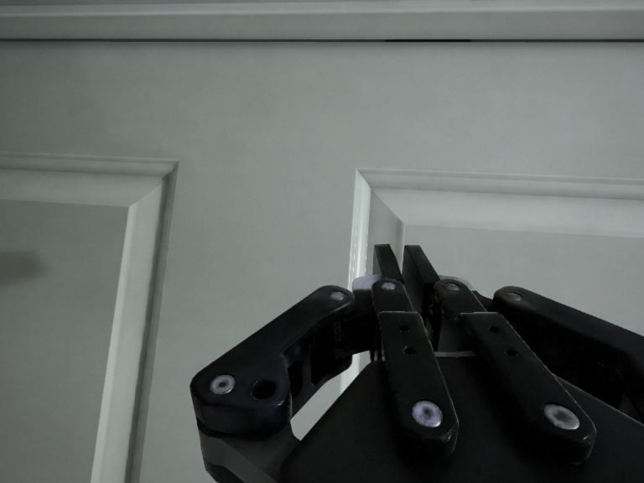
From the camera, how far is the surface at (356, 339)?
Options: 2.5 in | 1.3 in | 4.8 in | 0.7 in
4.8 in
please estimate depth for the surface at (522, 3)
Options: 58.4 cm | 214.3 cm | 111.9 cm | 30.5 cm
30.5 cm
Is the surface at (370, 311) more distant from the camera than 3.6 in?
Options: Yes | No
Yes
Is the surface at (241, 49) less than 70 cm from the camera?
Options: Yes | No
Yes
